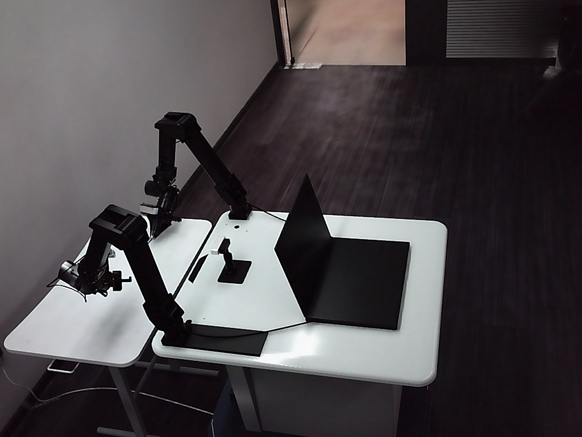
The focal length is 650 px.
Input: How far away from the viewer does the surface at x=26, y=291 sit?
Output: It's roughly 2.60 m from the lens.
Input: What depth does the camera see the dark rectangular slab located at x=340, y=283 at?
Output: It's about 1.93 m away.
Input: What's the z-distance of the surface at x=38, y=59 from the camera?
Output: The surface at x=38, y=59 sits about 2.57 m away.
